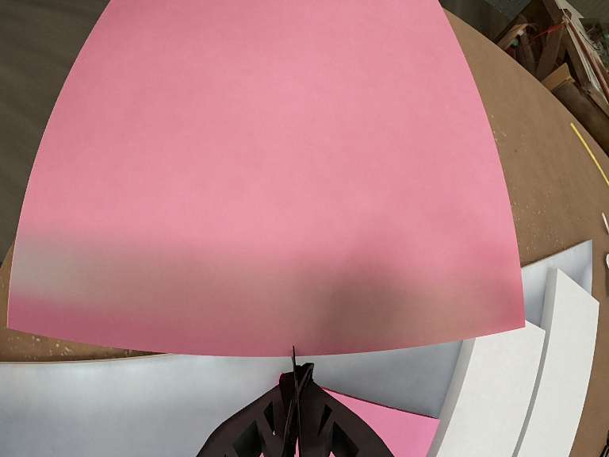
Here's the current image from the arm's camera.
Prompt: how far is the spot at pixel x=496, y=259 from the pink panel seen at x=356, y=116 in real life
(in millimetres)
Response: 83 mm

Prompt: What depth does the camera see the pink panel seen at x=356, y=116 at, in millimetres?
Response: 119 mm

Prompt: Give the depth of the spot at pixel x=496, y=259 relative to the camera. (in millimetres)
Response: 116 mm

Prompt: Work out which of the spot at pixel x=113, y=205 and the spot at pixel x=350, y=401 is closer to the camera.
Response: The spot at pixel x=113, y=205

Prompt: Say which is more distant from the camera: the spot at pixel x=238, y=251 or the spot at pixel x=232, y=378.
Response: The spot at pixel x=232, y=378

